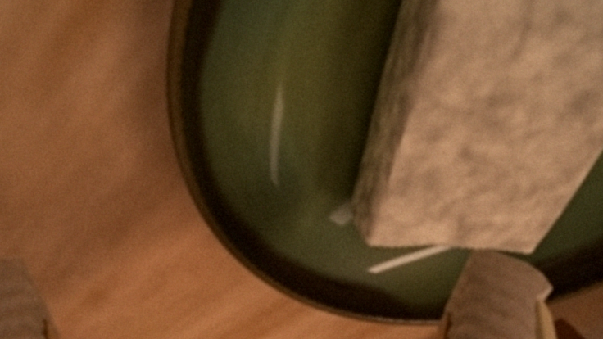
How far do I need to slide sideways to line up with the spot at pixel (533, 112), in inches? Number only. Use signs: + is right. 3.3
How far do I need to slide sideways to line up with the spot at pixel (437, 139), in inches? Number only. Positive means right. 2.3
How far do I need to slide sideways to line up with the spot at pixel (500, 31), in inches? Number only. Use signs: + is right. 2.6
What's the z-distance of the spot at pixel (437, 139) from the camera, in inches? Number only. 4.9
